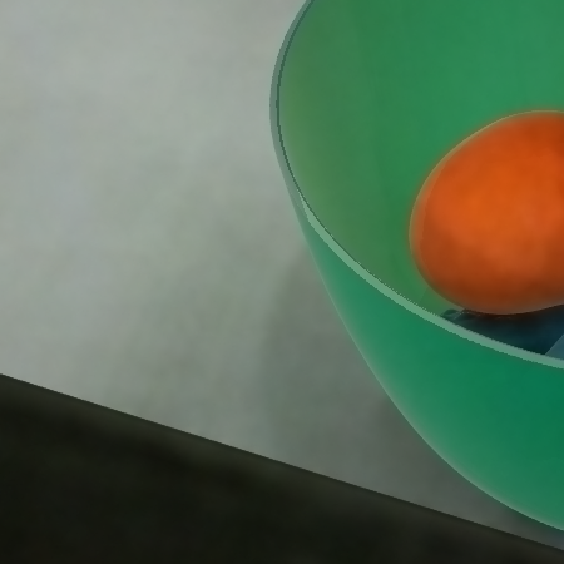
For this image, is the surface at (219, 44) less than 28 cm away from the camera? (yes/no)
No
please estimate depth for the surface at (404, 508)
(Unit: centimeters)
42.5 cm
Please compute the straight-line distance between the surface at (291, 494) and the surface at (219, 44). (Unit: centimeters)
26.2 cm
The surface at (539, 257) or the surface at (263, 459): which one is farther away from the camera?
The surface at (539, 257)
